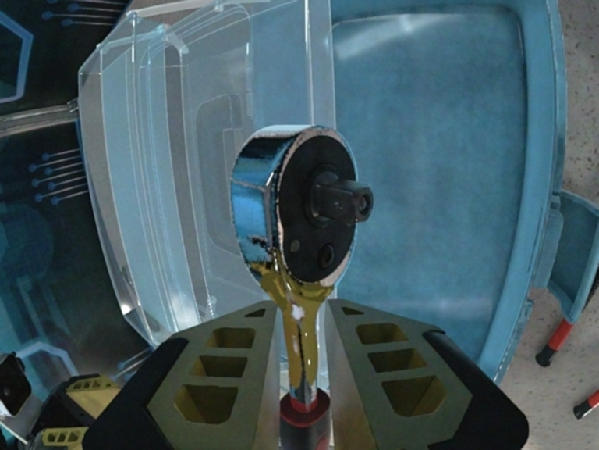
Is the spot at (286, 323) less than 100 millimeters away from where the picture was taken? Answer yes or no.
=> yes
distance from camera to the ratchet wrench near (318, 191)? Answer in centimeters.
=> approx. 5.4 centimeters
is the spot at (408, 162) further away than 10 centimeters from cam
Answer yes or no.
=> yes
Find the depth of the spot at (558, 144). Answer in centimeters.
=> approx. 8.1 centimeters
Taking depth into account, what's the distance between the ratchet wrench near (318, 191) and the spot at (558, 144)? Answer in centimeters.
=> approx. 10.1 centimeters
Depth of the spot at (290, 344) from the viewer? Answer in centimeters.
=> approx. 7.3 centimeters
